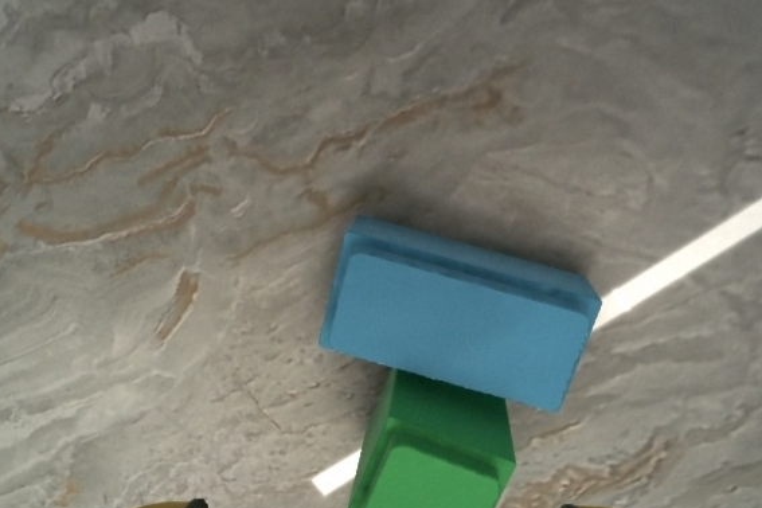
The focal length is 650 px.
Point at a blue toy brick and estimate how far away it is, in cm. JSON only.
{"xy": [378, 274], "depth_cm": 15.2}
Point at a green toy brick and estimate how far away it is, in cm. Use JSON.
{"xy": [457, 437], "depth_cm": 14.9}
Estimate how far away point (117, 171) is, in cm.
17.6
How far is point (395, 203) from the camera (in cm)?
17.1
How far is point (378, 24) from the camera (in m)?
0.158
